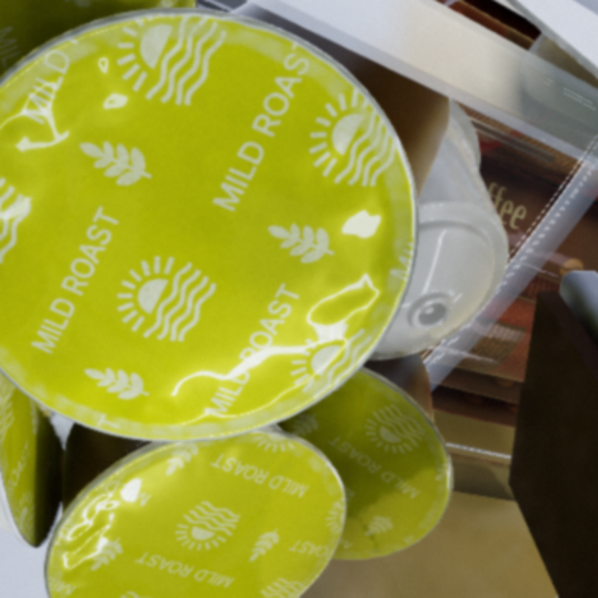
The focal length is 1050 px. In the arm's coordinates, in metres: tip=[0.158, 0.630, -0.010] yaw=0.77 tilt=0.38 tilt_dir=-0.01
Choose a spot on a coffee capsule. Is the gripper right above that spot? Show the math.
Coffee capsule: at (102, 244)
Going straight down, the gripper lands at: (206, 334)
Gap right in the picture ≈ -0.011 m
Gap up in the picture ≈ 0.012 m
Picture right, in the arm's axes = (cos(yaw), sin(yaw)) = (cos(0.77), sin(0.77)) = (0.718, 0.696)
Picture up, in the arm's axes = (-sin(yaw), cos(yaw)) = (-0.696, 0.718)
Move = gap right · picture right + gap up · picture up = -0.011 · (0.718, 0.696) + 0.012 · (-0.696, 0.718) = (-0.016, 0.001) m
Target = tip + move = (0.158, 0.630) + (-0.016, 0.001) = (0.142, 0.631) m
Length of the move = √((-0.016)² + 0.001²) = 0.016 m
Lined up (within 0.02 m)? 0.016 < 0.02, so yes
